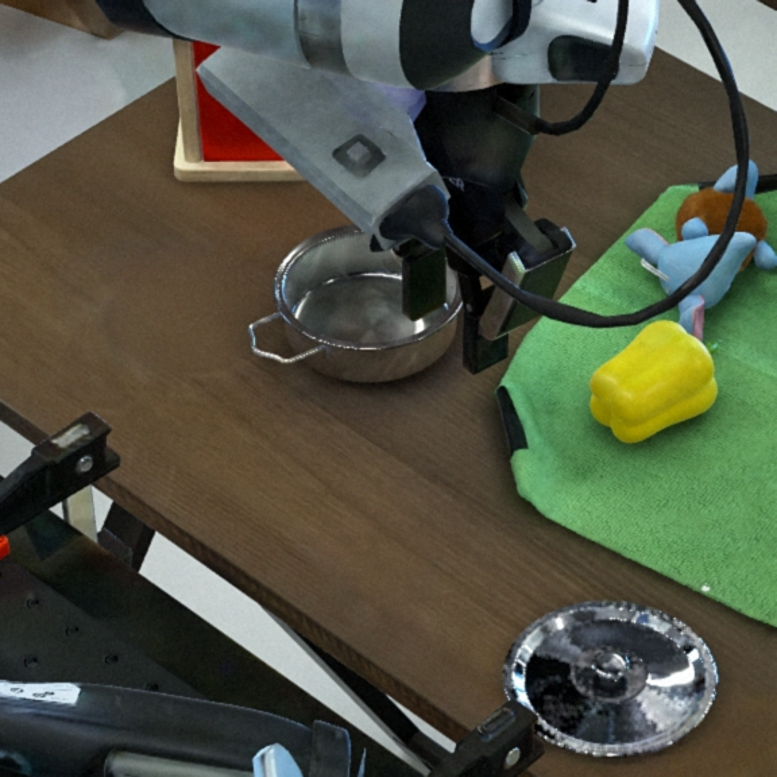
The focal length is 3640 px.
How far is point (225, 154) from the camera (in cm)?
197.1
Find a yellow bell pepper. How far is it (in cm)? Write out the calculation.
Location: (665, 394)
Edges: (609, 426), (703, 344)
Size in pixels = √((703 − 609)² + (426 − 344)²) = 125 px
Real size ≈ 6.1 cm
Depth = focal length × real size ÷ size in pixels = 3640 × 6.1 ÷ 125 = 177.6 cm
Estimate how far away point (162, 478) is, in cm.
180.6
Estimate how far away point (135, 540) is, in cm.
224.7
